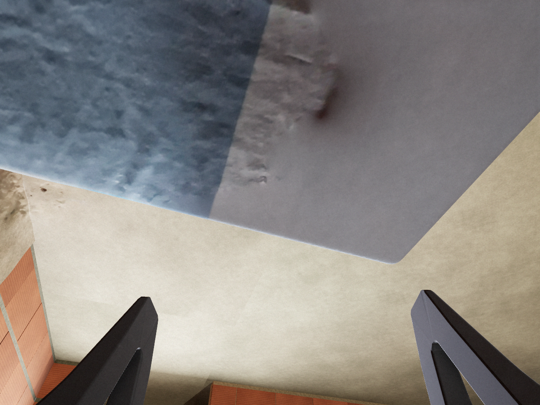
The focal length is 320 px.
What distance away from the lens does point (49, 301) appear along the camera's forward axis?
165.0 centimetres

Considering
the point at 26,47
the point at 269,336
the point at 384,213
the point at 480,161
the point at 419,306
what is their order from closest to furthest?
the point at 419,306
the point at 26,47
the point at 480,161
the point at 384,213
the point at 269,336

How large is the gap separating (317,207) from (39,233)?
4.834ft

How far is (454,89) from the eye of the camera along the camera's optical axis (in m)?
0.195

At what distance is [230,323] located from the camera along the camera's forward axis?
1783mm

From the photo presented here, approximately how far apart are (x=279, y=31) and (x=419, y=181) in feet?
0.484

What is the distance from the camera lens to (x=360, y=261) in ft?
4.721

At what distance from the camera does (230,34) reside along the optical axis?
17.5cm

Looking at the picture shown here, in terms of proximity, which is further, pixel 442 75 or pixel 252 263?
pixel 252 263

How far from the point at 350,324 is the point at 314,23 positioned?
1.844m

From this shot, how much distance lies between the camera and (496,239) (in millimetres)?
1346

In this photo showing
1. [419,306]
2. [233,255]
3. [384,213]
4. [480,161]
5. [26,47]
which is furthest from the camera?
[233,255]

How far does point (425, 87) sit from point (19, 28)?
0.768 feet

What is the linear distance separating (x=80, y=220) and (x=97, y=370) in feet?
4.614

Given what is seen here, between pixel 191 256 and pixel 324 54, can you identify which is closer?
pixel 324 54

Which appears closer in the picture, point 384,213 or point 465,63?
point 465,63

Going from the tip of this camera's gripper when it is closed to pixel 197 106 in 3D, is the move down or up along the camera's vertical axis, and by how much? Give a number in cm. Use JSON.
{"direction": "up", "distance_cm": 9.5}

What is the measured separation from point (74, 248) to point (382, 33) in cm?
154.7

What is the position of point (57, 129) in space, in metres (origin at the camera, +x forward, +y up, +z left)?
(0.212, 0.049, 0.142)

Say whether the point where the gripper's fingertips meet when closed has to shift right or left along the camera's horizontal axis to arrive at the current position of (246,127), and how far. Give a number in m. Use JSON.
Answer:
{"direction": "left", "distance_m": 0.021}

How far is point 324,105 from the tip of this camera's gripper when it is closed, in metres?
0.137

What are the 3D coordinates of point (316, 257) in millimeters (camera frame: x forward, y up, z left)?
(1421, -244, -208)

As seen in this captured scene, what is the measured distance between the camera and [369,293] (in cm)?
160.0

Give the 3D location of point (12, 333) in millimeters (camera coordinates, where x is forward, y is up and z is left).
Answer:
(1399, -575, 1132)

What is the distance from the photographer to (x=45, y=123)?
0.209 meters

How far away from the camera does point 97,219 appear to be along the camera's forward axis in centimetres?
127.5

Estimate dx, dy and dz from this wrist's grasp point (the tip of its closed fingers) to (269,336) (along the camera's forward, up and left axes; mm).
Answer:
(1768, -757, 6)
